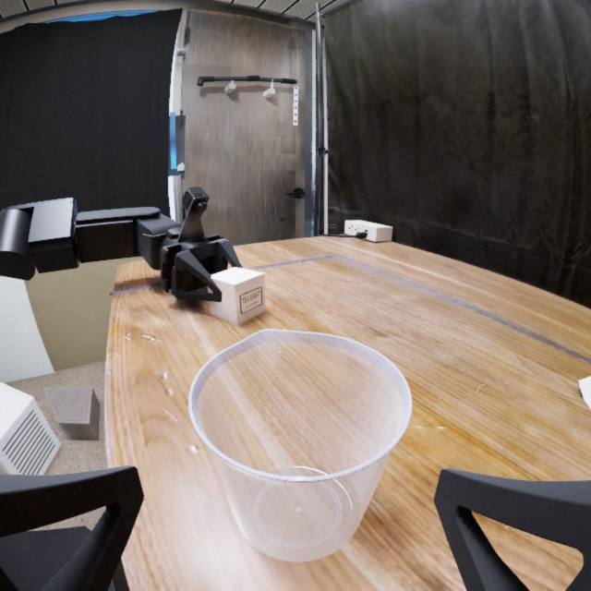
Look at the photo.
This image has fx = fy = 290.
> how far behind the clear measuring cup near (285, 456), depth-wise, is the white power outlet box near (370, 229) in cm? Answer in a sentence.
The offset in depth of the white power outlet box near (370, 229) relative to the clear measuring cup near (285, 456) is 63.7 centimetres.
> I need the actual distance from the point at (64, 124) to the white power outlet box near (370, 229), not the on-screen one. I need it in cm. Answer in a sentence.
The white power outlet box near (370, 229) lies at a distance from the point at (64, 124) of about 175.9 centimetres.
> Is the small white box near (240, 303) at a shallower depth than the point at (6, 412)? Reply YES or NO.
YES.
